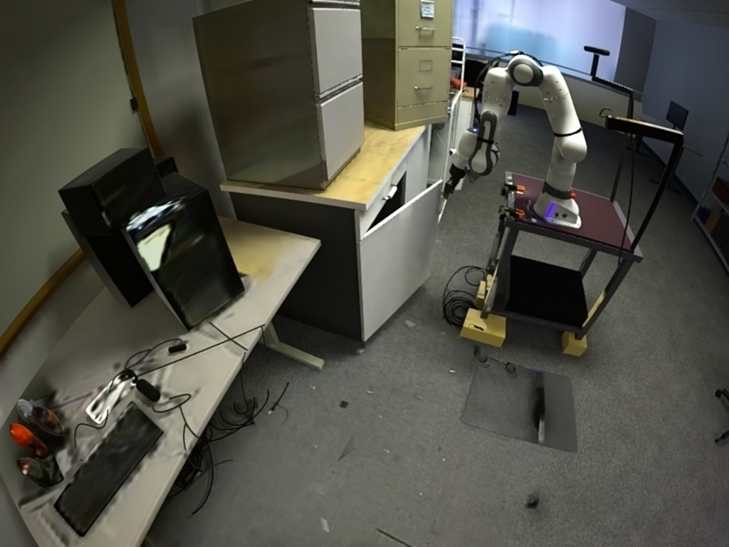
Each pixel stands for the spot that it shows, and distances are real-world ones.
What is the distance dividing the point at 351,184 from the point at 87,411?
1143 mm

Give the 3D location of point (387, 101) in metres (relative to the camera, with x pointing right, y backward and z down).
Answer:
(0.116, -1.462, -0.862)

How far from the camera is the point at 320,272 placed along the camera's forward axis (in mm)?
1362

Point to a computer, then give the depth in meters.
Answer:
(198,243), 0.773 meters

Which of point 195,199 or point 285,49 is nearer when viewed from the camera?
point 195,199

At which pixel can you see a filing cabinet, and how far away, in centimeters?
(289, 124), 96.1 centimeters

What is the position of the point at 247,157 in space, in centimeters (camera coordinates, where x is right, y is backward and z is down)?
(-44.0, -110.7, -43.4)

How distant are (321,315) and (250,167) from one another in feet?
2.609

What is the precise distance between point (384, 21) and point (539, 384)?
194.6 centimetres

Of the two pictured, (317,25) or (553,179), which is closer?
(317,25)

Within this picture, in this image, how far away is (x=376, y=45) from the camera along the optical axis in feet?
4.313

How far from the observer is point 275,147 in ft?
3.405

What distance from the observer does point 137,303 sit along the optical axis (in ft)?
3.109

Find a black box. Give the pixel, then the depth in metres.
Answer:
[106, 191], 0.549 metres

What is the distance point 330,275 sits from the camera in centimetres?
135.3

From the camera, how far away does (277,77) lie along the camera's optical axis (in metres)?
0.850

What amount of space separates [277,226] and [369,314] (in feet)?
1.862

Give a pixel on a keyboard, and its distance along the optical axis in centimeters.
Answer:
(136, 429), 62.0 centimeters

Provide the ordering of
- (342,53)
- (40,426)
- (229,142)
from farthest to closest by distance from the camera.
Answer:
(229,142) > (342,53) > (40,426)

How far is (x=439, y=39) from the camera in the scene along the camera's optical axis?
1300 millimetres

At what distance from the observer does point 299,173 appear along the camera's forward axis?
1.086m
